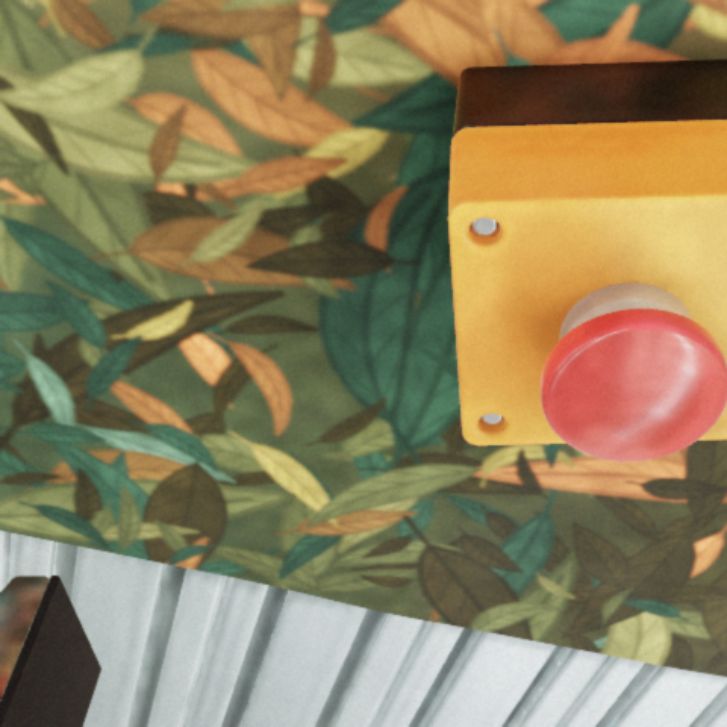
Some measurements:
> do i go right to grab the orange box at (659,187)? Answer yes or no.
yes
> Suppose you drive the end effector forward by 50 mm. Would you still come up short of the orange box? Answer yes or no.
yes
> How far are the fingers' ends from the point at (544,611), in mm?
287 mm
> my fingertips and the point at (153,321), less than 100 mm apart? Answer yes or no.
no
